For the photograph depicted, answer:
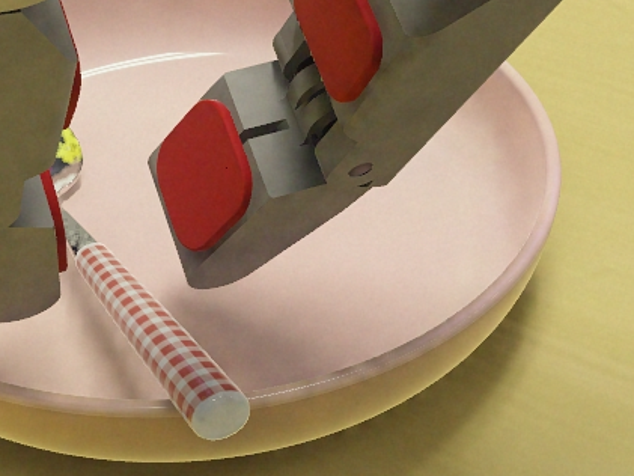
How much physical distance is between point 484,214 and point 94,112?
5.35 inches

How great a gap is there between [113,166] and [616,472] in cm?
17.9

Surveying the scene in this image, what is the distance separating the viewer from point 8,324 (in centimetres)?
33.8

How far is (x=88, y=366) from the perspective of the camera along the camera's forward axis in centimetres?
32.6

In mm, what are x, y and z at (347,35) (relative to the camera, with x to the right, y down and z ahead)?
(6, -40, 252)

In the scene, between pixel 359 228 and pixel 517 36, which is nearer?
pixel 517 36

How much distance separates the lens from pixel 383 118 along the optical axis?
0.855 feet

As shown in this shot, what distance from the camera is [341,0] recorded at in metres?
0.252

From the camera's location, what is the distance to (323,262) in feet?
1.177

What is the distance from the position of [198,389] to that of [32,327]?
93 millimetres

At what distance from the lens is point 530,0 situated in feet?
0.781

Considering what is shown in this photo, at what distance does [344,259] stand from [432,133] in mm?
91

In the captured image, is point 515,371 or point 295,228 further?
point 515,371

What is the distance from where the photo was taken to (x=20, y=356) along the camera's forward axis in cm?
32.9

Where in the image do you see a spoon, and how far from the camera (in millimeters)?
[172, 351], 274 millimeters

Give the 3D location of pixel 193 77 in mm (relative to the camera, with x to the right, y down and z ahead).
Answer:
(-42, -55, 434)

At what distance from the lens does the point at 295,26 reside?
0.282 m

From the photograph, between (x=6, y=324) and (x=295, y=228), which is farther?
(x=6, y=324)
